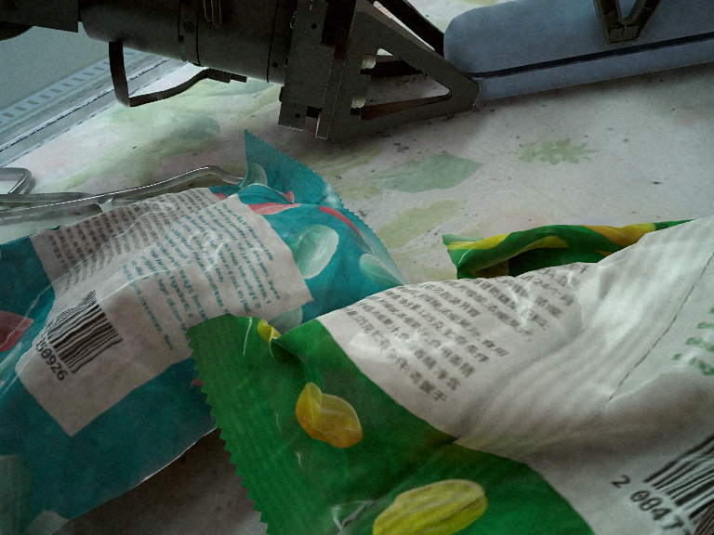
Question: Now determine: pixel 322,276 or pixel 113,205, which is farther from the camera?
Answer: pixel 113,205

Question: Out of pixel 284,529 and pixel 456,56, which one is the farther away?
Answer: pixel 456,56

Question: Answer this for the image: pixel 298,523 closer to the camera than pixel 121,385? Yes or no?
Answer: yes

